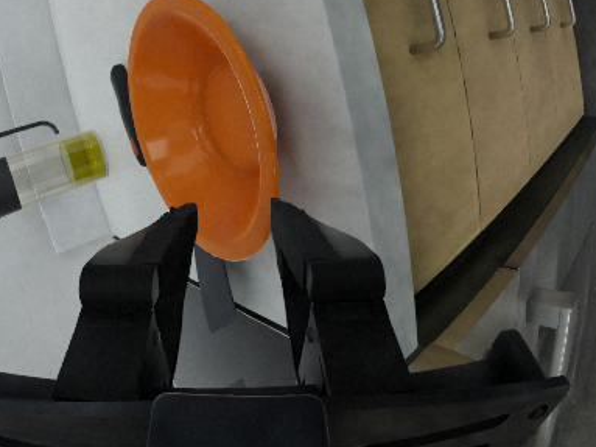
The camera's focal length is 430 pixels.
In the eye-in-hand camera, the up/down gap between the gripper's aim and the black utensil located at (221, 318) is 165 mm down.
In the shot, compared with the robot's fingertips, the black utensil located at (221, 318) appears lower.
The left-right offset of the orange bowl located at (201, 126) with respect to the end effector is 23 mm left.
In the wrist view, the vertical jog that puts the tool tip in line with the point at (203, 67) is 21 mm up.
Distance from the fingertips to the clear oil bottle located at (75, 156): 438 mm.
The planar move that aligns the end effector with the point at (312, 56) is 40 mm right and 48 mm up.
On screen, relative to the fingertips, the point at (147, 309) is lower.
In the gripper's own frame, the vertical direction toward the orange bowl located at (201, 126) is down.
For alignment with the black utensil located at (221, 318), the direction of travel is left.
